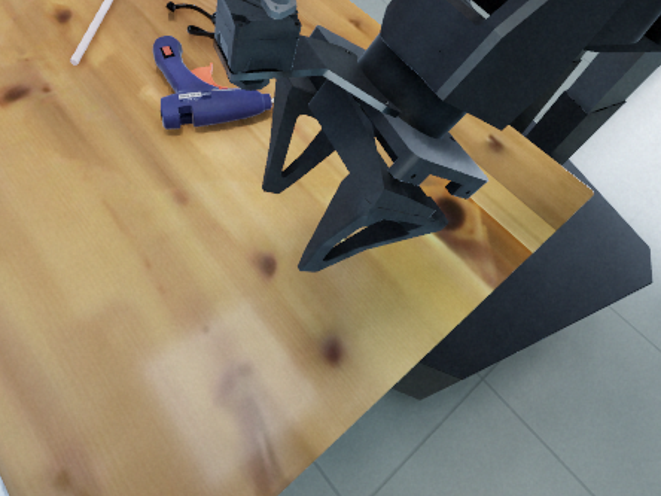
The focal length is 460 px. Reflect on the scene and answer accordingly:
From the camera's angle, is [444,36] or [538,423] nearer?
[444,36]

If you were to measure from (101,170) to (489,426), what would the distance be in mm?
991

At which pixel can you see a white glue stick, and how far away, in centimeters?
(76, 54), 40.5 centimeters

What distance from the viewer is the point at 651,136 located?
1624 mm

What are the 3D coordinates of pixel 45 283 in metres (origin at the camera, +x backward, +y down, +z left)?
(-0.313, 0.025, 0.207)

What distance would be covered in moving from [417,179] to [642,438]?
1.22m

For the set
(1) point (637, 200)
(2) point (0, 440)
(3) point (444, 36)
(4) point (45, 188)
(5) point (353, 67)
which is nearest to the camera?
(3) point (444, 36)

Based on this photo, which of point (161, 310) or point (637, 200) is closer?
point (161, 310)

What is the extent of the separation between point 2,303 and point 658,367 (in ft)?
4.54

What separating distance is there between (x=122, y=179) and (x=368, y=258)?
0.696 feet

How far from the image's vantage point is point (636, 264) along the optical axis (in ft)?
3.40

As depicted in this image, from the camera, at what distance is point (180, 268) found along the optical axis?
0.34 m

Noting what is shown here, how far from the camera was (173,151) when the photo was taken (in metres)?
0.39

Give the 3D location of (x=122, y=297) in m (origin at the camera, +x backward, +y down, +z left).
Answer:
(-0.320, 0.034, 0.151)

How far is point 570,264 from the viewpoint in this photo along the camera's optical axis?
1.00 m

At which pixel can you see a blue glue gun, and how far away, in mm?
(206, 94), 388 mm

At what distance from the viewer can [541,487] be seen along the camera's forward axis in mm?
1044

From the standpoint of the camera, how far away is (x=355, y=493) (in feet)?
3.15

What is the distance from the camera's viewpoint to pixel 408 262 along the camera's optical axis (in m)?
0.38
